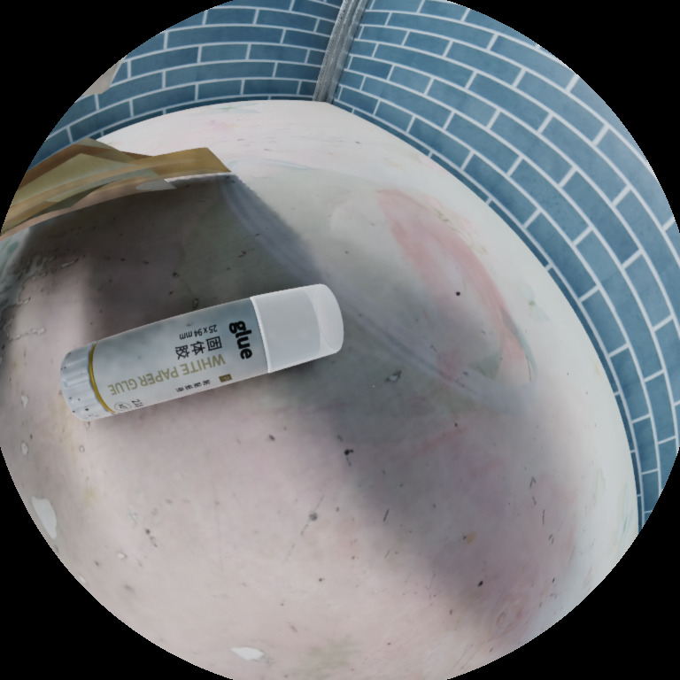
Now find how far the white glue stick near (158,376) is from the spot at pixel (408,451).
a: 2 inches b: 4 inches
b: 4 inches

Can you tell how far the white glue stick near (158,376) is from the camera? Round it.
2 inches

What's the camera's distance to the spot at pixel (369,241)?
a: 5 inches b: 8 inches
a: 5 inches

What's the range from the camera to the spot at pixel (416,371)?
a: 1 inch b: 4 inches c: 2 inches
b: 4 inches

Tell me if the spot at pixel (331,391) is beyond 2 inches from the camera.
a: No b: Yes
b: Yes

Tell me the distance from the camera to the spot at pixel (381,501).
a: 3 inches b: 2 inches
a: 3 inches

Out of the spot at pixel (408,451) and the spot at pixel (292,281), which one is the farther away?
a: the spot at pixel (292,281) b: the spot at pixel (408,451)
a: the spot at pixel (292,281)

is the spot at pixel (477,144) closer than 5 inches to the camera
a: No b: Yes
a: No

